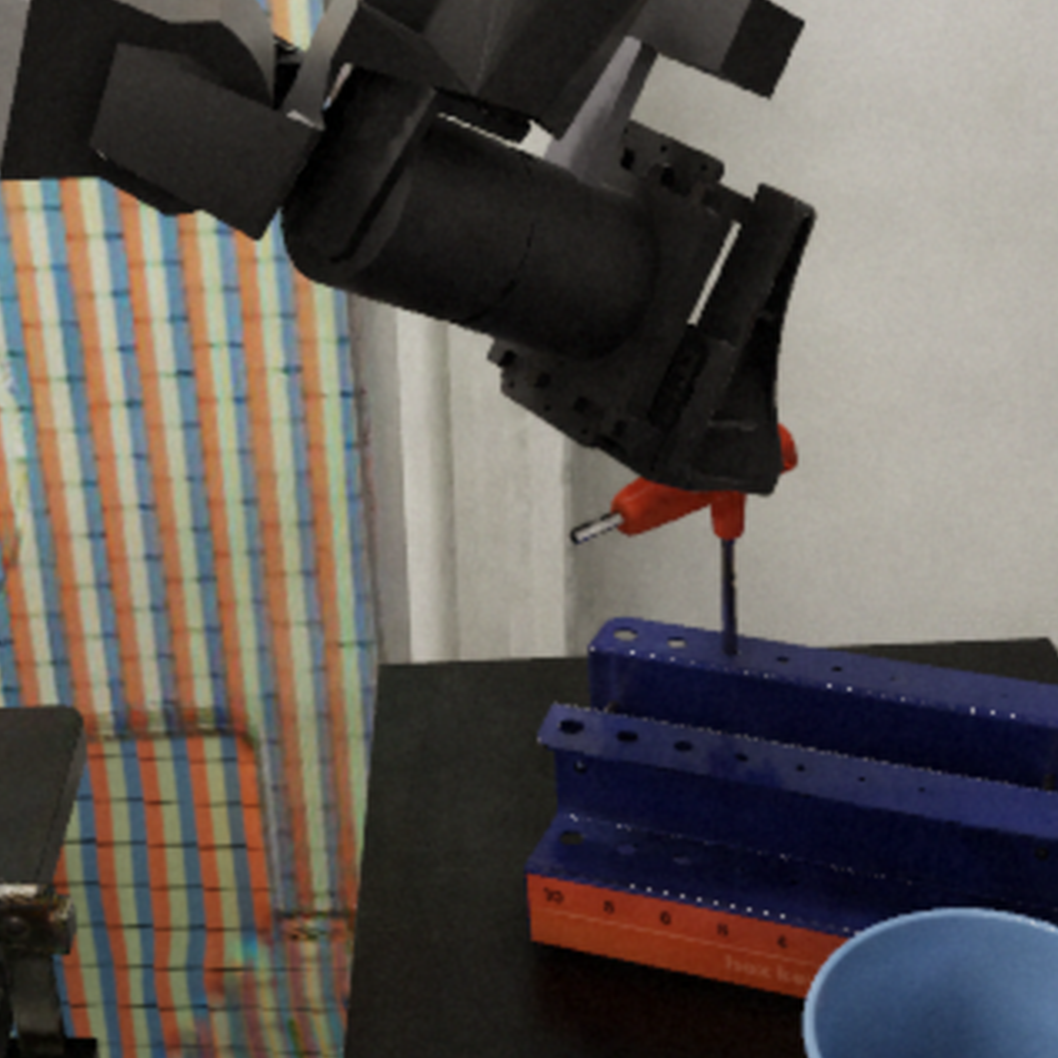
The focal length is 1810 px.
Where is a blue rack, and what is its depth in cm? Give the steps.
Position in the image: (852, 775)
Edges: (776, 990), (831, 651)
Apparent size = sqrt((831 - 776)^2 + (990 - 651)^2) = 343 px
True size: about 12.8 cm
Depth = focal length * true size / apparent size = 1810 * 12.8 / 343 = 67.5 cm
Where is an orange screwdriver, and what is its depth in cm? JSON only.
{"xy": [645, 515], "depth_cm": 63.0}
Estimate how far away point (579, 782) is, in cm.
67.5
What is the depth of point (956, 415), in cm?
170.9
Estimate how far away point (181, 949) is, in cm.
167.6
